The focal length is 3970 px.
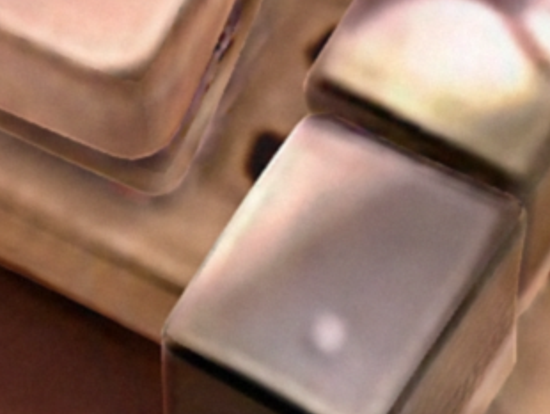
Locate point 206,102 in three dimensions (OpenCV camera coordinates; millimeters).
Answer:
(-8, -13, 484)

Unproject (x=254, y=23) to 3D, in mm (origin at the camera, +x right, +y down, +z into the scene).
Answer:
(-3, -23, 495)

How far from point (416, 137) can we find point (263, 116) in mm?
53

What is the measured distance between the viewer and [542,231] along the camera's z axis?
17.94 inches

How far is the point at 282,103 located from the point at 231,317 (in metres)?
0.066

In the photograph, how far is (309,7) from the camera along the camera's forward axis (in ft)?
1.626

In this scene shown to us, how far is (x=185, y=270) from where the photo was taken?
1.578 feet

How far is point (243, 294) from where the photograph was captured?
430 millimetres

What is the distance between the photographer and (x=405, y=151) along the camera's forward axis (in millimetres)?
438

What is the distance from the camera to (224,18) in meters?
0.480

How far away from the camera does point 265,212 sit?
0.435 m

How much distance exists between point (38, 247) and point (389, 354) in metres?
0.078

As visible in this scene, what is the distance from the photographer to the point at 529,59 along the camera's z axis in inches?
17.35

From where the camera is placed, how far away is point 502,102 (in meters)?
0.439

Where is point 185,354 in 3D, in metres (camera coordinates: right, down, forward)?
(-0.010, 0.016, 0.429)

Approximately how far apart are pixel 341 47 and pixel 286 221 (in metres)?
0.022

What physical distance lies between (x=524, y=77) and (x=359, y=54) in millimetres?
19
